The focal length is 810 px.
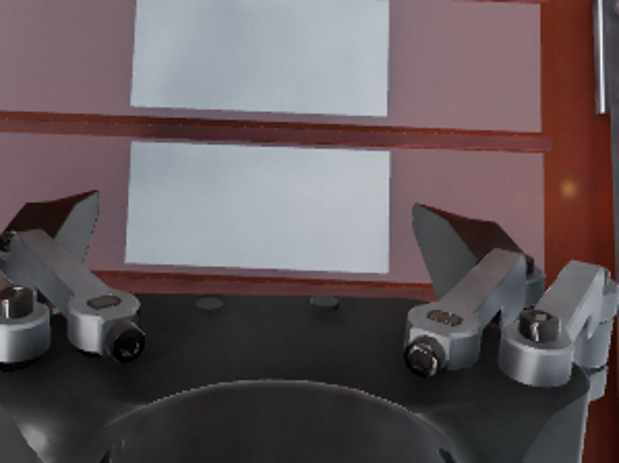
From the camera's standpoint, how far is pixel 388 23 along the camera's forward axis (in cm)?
24.1

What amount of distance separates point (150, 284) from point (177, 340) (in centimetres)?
11.1

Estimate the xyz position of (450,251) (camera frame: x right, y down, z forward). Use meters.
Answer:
(0.032, 0.004, 0.195)

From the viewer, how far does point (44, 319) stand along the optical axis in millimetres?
118

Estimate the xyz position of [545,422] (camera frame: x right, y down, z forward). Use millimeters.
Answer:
(31, 25, 117)

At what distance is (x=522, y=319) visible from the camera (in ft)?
0.408

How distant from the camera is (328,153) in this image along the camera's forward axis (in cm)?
23.9

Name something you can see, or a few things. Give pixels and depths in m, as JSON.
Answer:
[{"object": "translucent film", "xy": [83, 63], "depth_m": 0.233}]

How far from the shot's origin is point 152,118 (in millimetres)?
237

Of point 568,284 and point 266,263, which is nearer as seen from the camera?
point 568,284

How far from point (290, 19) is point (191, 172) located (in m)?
0.055

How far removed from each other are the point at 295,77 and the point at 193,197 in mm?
47

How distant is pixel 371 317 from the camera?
14.1cm

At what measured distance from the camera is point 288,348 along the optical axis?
129 millimetres

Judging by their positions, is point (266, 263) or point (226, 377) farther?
point (266, 263)

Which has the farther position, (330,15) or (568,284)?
(330,15)

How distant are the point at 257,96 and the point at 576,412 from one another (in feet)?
0.465

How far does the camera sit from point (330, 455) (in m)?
0.084
